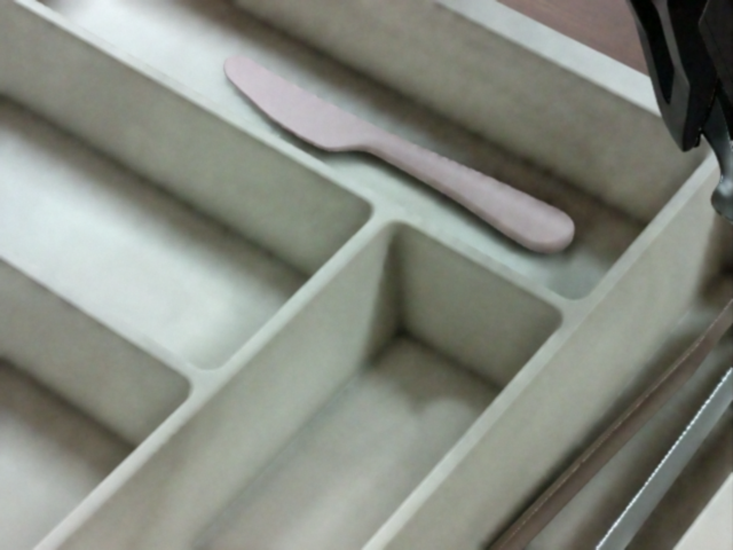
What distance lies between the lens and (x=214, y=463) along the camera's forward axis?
653 mm

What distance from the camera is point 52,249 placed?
74.4 centimetres

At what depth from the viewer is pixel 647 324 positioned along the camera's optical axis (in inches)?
27.58

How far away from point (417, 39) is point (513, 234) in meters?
0.096

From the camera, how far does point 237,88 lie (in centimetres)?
80.2

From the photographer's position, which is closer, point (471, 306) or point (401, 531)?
point (401, 531)

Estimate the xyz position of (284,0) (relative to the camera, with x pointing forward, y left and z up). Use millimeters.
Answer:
(814, 35, 118)

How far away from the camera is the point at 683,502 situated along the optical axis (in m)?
0.667

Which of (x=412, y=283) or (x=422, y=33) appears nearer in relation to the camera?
(x=412, y=283)

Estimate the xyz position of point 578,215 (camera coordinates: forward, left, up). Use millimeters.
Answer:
(755, -84, 23)

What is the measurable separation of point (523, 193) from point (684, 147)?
21.4 centimetres

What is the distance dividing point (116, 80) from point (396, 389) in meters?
0.170

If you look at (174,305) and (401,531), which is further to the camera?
(174,305)

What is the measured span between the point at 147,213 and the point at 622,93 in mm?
193

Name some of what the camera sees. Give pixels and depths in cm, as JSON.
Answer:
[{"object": "pale pink plastic knife", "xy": [309, 116], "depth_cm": 78.4}]

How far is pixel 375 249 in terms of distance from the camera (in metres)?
0.689

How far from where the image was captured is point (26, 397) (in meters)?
0.698

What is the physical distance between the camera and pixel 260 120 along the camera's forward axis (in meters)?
0.789
